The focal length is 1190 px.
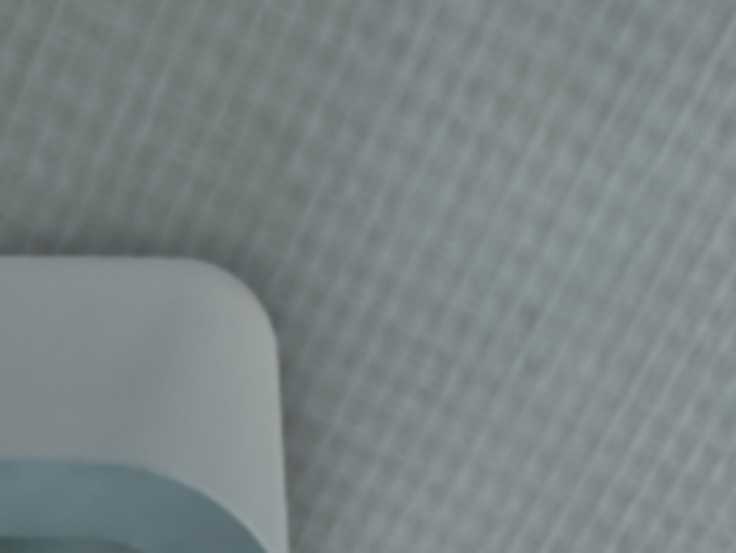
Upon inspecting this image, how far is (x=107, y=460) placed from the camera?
0.164 metres

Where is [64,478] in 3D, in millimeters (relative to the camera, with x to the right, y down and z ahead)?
(-42, 28, 162)

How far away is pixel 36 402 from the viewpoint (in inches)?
7.50

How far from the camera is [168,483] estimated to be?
0.163 metres

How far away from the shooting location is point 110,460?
16.4cm

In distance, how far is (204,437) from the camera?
0.615ft

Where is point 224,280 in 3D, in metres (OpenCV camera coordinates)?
(-0.037, 0.001, 0.304)

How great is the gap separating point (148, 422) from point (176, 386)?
21mm

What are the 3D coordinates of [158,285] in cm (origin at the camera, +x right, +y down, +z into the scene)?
(-5.0, 0.2, 27.9)

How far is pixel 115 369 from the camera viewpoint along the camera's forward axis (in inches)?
8.27

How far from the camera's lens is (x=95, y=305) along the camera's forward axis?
0.844 feet

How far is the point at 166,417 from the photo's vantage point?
0.189 metres

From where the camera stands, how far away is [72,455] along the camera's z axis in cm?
16.7
